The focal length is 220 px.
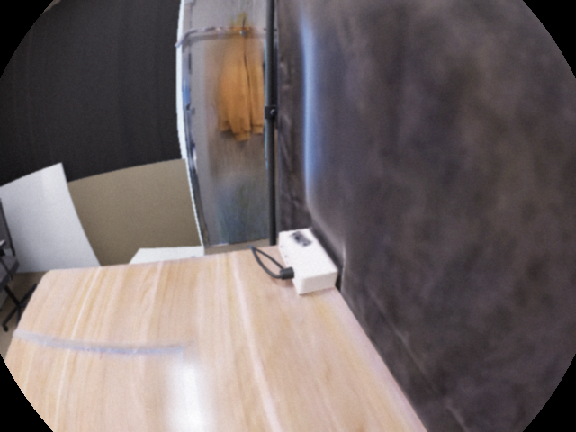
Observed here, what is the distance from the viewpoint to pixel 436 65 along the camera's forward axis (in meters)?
0.118

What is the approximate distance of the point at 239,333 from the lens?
0.298 meters

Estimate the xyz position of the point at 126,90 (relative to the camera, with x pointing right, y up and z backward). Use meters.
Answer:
(-1.057, 0.821, -0.997)

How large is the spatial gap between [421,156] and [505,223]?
0.093 metres

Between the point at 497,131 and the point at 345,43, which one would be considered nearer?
the point at 497,131

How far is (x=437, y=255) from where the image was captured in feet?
0.530

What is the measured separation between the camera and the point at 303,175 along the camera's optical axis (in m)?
0.469

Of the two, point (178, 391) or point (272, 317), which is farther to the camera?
point (272, 317)

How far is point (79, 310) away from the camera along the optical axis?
265mm

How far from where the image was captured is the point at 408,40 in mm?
130

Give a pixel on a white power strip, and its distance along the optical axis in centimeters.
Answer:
(313,276), 35.2 centimeters

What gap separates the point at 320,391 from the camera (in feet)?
0.723

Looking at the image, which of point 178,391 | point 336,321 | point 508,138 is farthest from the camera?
point 336,321

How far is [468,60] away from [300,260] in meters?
0.365

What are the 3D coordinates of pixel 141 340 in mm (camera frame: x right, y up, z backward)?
(-233, -198, -256)

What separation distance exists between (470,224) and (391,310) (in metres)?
0.152

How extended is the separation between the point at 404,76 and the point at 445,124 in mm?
60

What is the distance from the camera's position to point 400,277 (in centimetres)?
21.1
